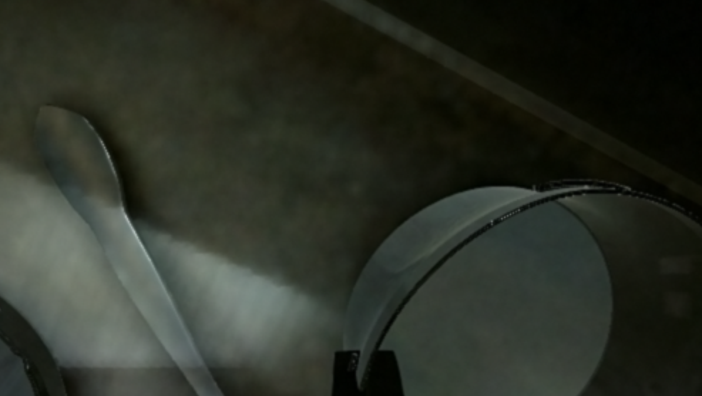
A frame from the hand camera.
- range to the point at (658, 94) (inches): 3.8
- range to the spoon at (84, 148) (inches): 5.0
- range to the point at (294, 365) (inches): 5.9
